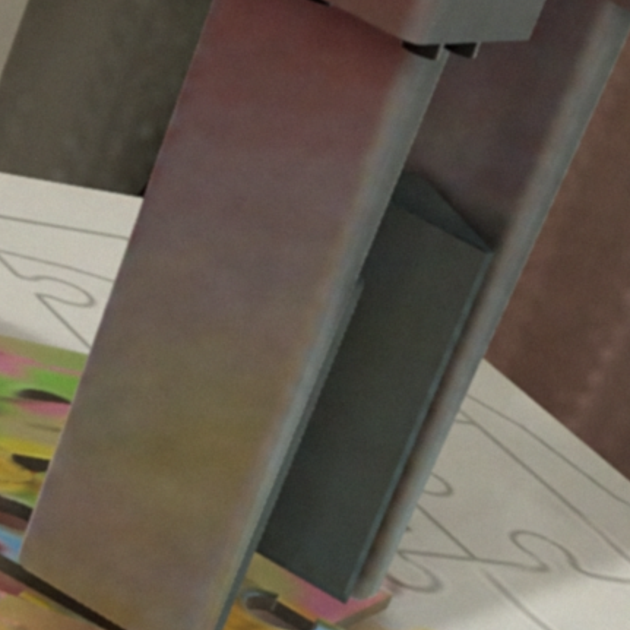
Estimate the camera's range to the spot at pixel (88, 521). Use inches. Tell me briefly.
14.6 inches.

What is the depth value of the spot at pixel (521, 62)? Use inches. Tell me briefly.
Roughly 15.3 inches.

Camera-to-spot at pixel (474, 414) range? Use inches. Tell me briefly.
Around 20.2 inches.

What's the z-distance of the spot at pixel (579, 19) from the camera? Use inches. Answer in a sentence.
I'd say 15.2 inches.

